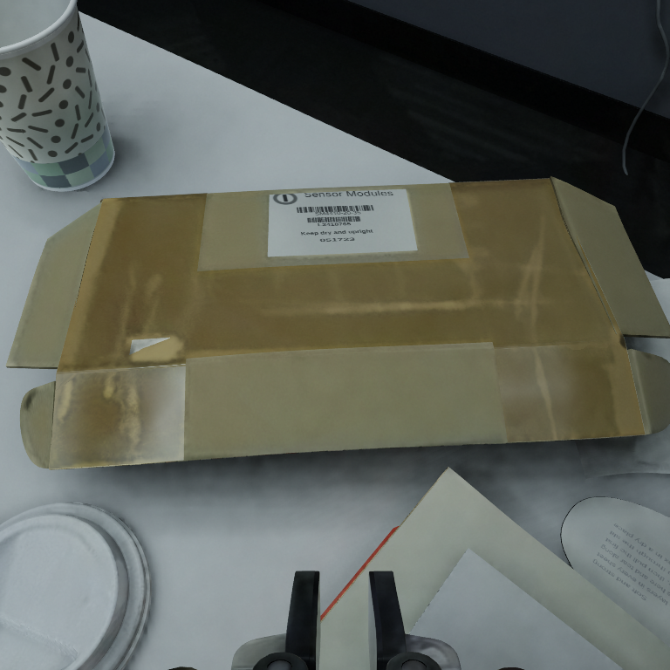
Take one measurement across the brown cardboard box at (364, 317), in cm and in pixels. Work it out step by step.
Real span: about 30.9 cm
Opposite edges: (14, 337), (658, 301)
Apparent span = sqrt((658 - 14)^2 + (337 - 301)^2) = 645 px
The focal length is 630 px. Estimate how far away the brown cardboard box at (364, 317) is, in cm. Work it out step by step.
Distance from the camera = focal length * real span / apparent span = 630 * 30.9 / 645 = 30.2 cm
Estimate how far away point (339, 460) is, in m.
0.323
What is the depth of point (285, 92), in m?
1.533
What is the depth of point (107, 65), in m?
0.480
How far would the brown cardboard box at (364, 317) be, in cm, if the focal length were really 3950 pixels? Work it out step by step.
Distance from the camera = focal length * real span / apparent span = 3950 * 30.9 / 645 = 189.2 cm
